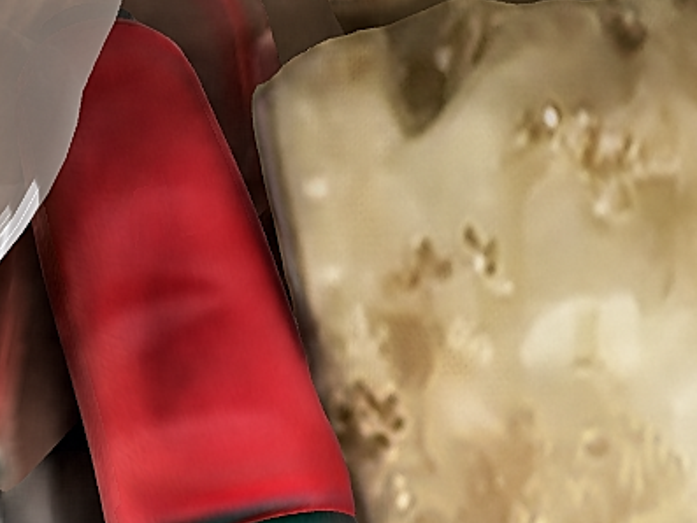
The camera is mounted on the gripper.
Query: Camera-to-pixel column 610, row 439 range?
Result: 235 mm
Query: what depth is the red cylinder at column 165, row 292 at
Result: 229 mm
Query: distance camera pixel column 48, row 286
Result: 248 mm
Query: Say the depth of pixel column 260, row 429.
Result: 217 mm
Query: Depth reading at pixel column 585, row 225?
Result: 253 mm
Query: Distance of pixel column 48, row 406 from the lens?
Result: 245 mm
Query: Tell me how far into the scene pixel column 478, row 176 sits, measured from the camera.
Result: 256 mm
